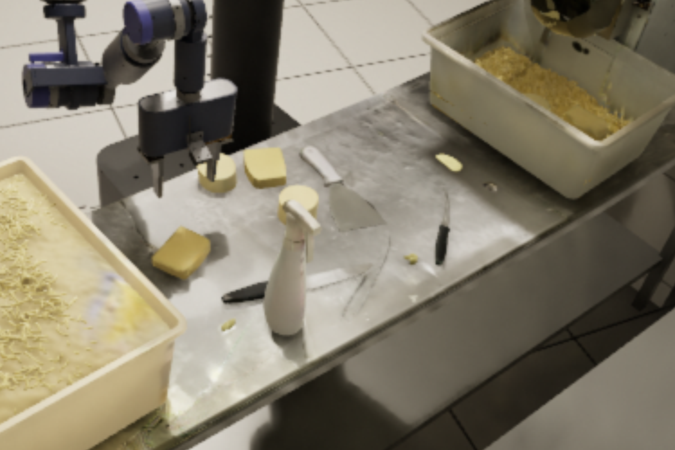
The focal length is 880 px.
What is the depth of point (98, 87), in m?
1.48
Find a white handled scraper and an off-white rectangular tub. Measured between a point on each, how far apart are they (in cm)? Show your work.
White handled scraper: at (351, 209), depth ≈ 161.5 cm
Off-white rectangular tub: at (522, 123), depth ≈ 167.7 cm
Offset in the image plane ≈ 37.2 cm
Depth offset = 167.7 − 161.5 = 6.2 cm
Total distance = √(offset in the image plane² + depth offset²) = √(37.2² + 6.2²) = 37.7 cm
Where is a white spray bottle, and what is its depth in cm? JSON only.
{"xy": [279, 310], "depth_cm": 135.2}
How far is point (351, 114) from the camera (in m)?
1.83
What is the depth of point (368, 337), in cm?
140.8
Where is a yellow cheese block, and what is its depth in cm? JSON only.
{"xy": [173, 258], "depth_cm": 145.6}
